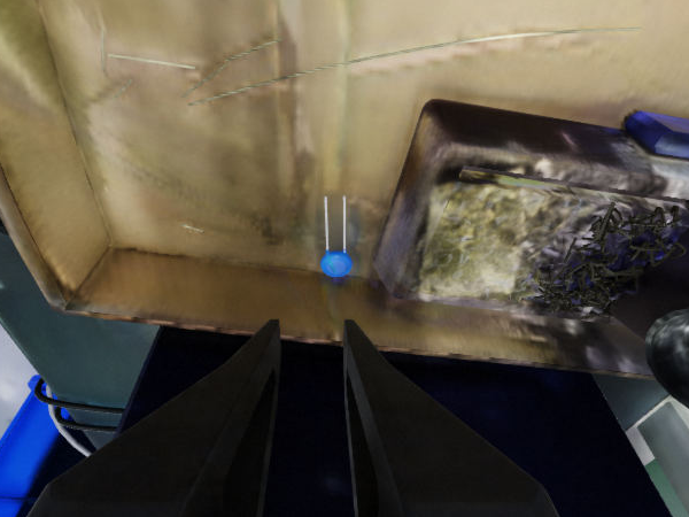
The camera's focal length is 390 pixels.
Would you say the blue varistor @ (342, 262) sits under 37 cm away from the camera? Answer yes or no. Yes
